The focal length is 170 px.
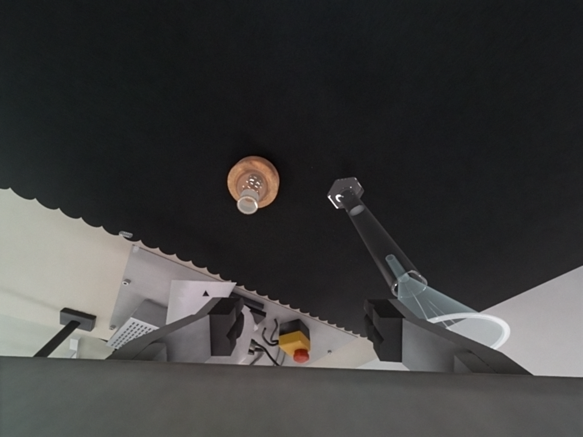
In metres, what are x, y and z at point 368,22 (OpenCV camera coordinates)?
(0.088, -0.227, 0.199)

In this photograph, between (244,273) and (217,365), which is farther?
(244,273)

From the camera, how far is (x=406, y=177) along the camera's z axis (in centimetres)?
29.3

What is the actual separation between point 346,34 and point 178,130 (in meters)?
0.255

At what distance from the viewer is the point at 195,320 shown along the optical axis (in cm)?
6.6

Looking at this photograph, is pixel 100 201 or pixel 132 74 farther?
pixel 100 201

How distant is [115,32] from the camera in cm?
20.3

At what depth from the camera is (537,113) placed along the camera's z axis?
0.804 feet

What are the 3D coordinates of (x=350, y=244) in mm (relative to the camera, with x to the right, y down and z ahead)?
(126, 55, 369)

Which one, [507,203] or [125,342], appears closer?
[507,203]

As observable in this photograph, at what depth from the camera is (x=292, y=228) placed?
1.142 feet

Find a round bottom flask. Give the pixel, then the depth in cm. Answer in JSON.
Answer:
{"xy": [249, 189], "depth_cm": 22.9}

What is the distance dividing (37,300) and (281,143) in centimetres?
78.7

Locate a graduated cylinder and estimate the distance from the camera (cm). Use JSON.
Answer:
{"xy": [367, 229], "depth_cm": 19.5}

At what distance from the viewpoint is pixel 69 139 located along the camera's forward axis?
0.863 feet

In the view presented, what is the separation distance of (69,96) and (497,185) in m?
0.673

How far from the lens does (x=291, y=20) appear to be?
0.198m

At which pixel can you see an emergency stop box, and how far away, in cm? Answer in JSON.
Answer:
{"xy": [298, 345], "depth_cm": 47.2}

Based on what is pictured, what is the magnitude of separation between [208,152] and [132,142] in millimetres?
114

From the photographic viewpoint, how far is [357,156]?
0.904 ft
